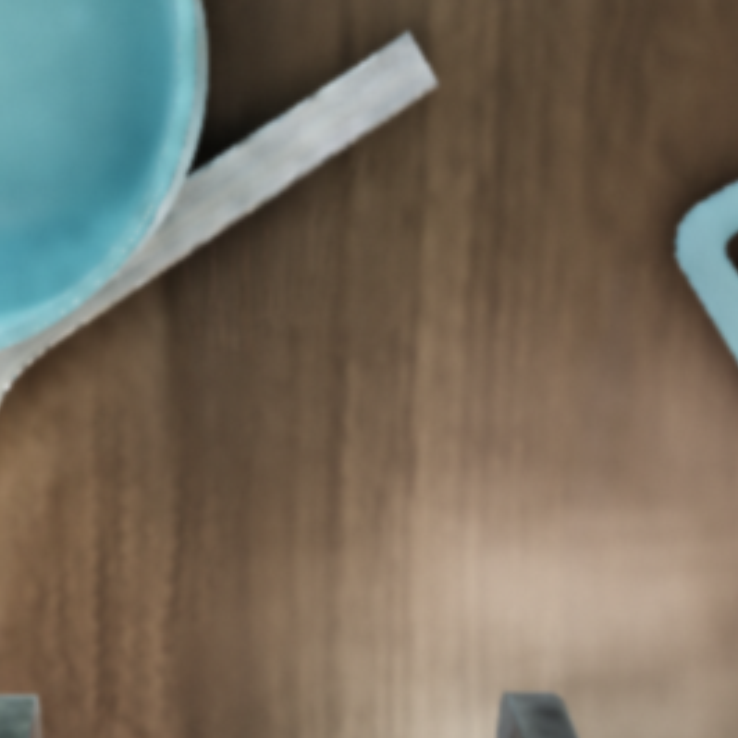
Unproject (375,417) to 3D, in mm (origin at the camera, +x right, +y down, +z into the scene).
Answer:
(1, 9, 265)

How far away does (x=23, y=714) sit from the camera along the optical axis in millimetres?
143

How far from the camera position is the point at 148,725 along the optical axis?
0.276 metres

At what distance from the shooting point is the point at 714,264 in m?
0.250

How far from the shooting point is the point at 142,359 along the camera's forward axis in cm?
26.5

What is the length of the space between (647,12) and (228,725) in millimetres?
153

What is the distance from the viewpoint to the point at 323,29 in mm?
255

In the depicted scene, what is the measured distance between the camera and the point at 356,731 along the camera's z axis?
0.901ft

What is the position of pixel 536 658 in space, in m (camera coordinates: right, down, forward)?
(0.032, 0.056, 0.271)

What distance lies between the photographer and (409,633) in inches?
10.68

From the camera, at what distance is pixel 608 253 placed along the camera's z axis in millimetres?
259

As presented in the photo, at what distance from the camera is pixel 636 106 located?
255 mm

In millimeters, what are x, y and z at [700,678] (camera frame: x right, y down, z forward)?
(63, 60, 270)
